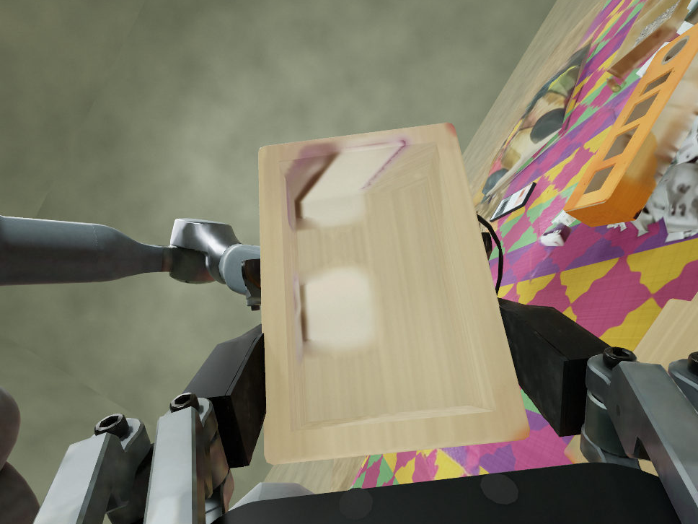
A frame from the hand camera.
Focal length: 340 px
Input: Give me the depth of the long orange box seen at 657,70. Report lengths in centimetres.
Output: 42.5 centimetres or so.
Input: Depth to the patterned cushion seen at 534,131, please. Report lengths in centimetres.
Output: It's roughly 92.9 centimetres from the lens.
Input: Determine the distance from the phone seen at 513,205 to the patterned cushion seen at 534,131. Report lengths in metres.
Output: Around 0.223 metres.
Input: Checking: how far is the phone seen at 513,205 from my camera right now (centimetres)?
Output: 88.8 centimetres or so.
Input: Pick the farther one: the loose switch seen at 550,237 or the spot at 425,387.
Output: I think the loose switch seen at 550,237.
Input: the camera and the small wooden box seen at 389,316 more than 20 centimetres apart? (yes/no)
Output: no
